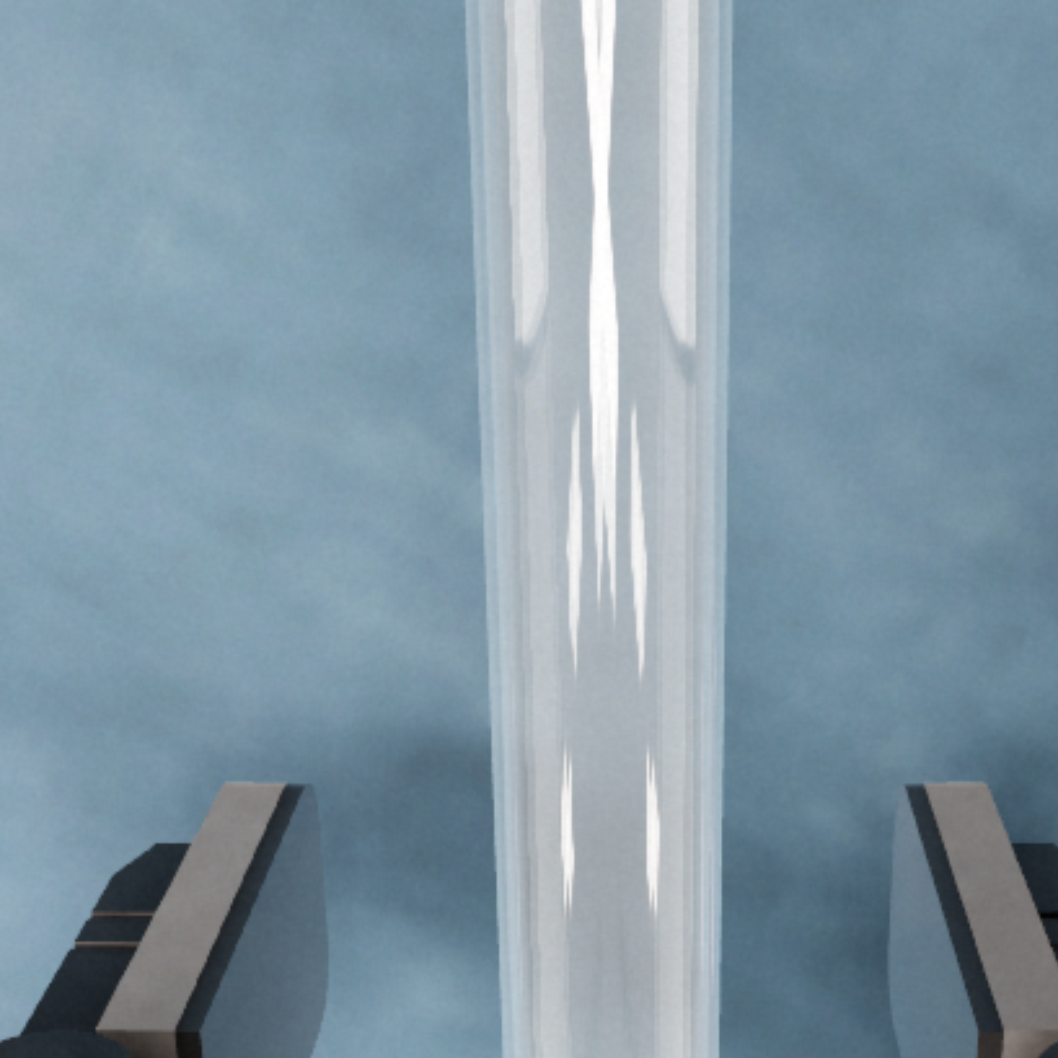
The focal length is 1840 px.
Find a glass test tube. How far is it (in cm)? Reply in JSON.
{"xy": [554, 37], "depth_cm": 12.7}
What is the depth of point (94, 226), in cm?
15.1
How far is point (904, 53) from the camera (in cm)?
14.7
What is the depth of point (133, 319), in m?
0.154
